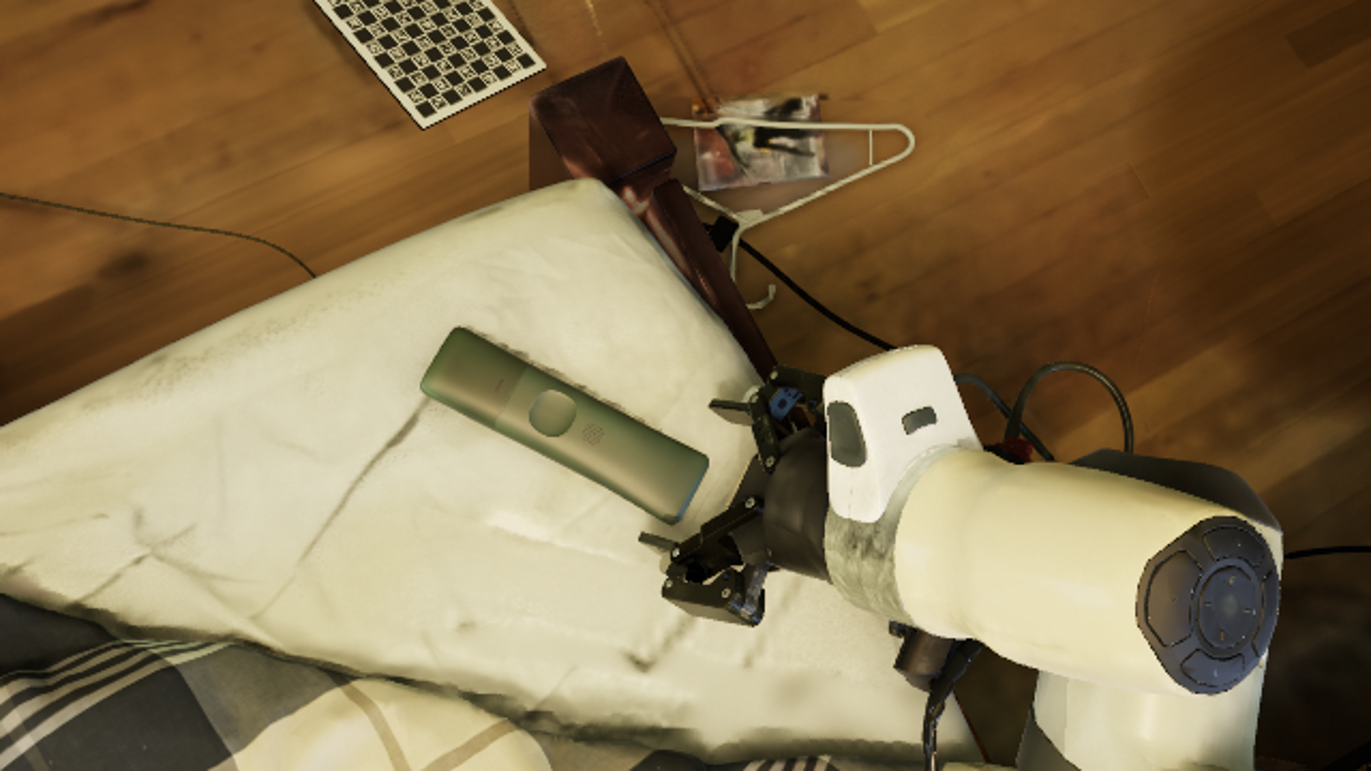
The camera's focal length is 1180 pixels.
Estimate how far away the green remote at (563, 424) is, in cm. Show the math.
Physical size ≈ 18.5 cm
Edge pixels: (435, 356), (696, 494)
Size in pixels = √((696 - 435)² + (494 - 356)²) = 295 px
Depth = focal length · physical size / size in pixels = 1180 · 18.5 / 295 = 74.0 cm
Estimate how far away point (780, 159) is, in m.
1.494
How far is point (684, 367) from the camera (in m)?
0.777
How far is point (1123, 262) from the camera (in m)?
1.531
